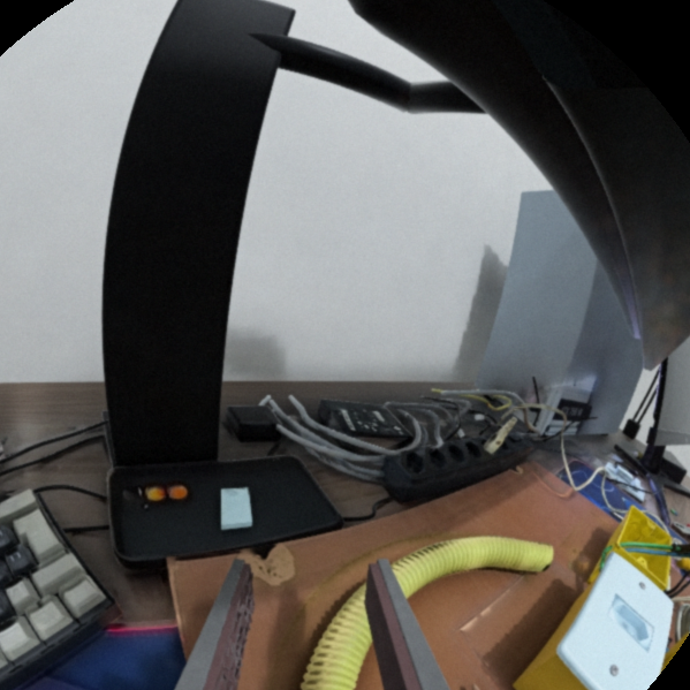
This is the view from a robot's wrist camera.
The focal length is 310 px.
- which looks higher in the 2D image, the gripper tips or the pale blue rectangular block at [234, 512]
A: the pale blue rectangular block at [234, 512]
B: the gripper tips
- A
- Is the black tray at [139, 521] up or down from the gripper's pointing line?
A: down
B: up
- A
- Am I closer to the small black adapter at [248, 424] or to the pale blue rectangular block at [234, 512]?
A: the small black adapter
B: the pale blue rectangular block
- B
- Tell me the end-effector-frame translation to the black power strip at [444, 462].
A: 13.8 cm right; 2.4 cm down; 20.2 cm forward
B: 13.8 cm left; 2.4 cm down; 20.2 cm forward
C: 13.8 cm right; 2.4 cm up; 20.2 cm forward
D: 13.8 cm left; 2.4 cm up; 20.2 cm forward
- A
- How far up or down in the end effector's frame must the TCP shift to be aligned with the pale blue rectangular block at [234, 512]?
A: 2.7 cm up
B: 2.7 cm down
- B
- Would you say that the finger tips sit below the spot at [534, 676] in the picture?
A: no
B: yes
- A
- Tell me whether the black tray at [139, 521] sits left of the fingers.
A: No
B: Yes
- B
